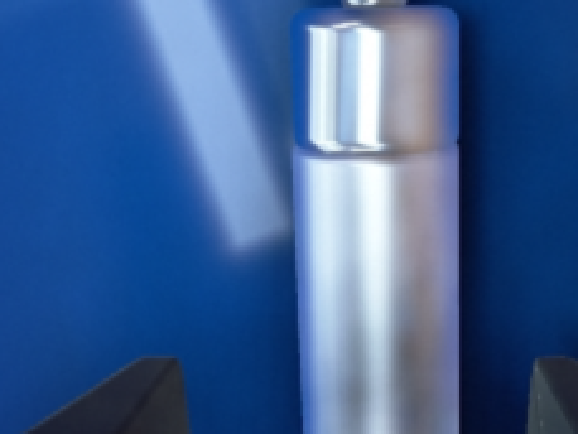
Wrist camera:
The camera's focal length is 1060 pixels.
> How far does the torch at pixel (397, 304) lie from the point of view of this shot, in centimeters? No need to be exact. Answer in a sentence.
In this image, the depth of the torch at pixel (397, 304) is roughly 8 centimeters.
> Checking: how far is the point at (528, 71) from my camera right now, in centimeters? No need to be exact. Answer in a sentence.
The distance between the lens and the point at (528, 71) is 8 centimeters.
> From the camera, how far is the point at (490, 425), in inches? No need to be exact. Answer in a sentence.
The point at (490, 425) lies at roughly 4 inches from the camera.
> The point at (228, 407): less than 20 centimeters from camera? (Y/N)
Y
